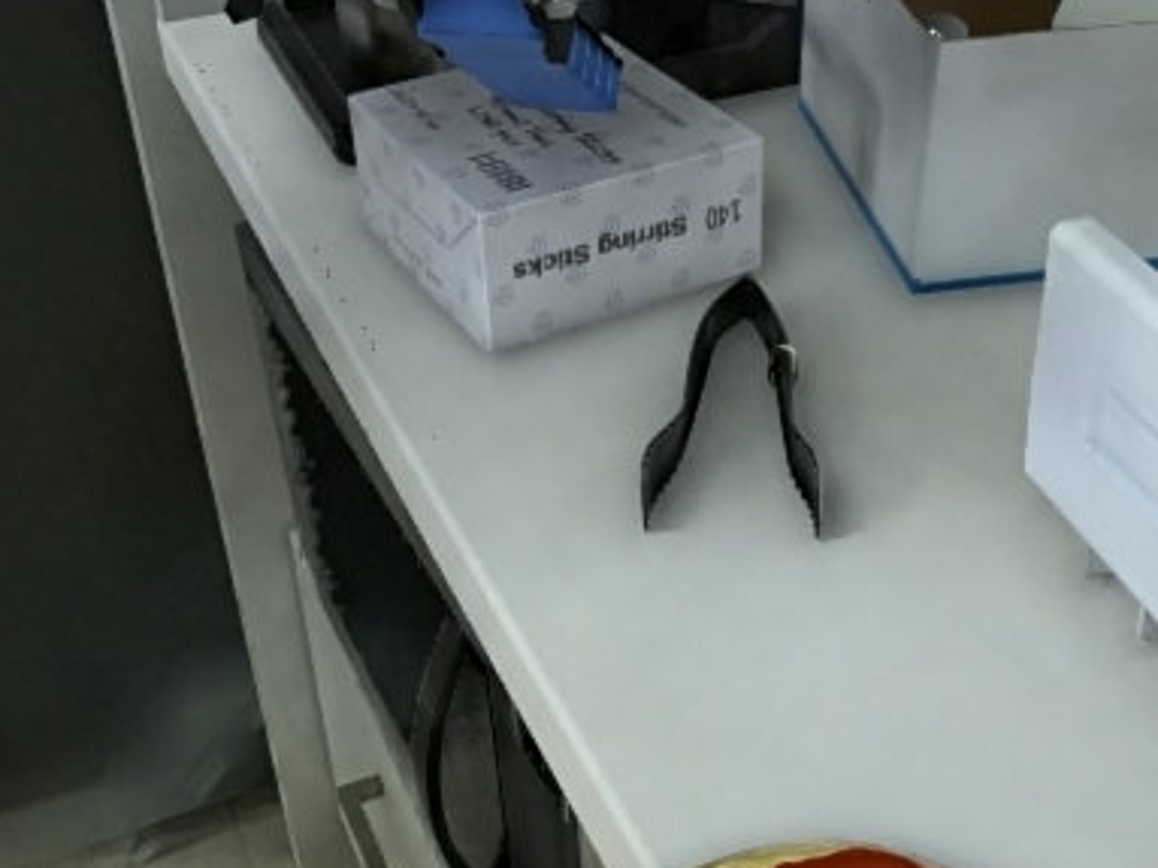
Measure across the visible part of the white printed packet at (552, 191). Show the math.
Actual span: about 19.0 cm
Endpoints: (378, 235), (761, 139)
Span in the image = sqrt((761 - 378)^2 + (235 - 139)^2) = 395 px
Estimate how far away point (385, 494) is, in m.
0.85
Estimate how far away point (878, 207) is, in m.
0.78
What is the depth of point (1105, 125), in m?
0.71
